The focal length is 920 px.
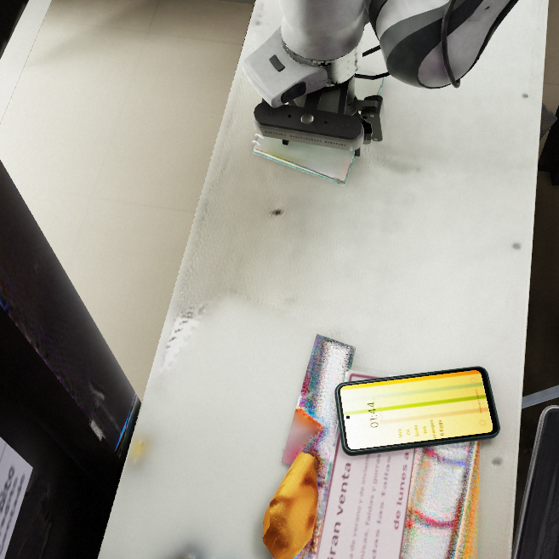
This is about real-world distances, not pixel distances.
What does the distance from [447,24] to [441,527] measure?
0.506 m

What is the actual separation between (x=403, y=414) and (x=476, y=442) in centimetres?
8.2

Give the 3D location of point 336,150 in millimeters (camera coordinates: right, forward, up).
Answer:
(73, 1157, 164)

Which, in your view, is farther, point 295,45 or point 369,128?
point 369,128

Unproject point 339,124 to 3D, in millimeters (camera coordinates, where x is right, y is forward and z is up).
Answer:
(65, 976, 166)

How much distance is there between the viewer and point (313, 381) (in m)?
1.030

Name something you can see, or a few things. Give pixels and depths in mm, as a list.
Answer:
- smartphone (440, 413): 995 mm

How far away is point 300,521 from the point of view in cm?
95.0

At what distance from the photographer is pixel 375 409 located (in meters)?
1.001

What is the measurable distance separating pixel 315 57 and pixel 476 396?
40.3 cm

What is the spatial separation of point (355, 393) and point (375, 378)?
33 mm

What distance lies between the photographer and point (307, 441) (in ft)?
3.287

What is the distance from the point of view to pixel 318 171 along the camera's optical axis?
1145 millimetres

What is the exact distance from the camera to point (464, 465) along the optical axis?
0.981 m

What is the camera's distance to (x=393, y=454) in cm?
98.9

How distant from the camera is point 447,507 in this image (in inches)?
37.93
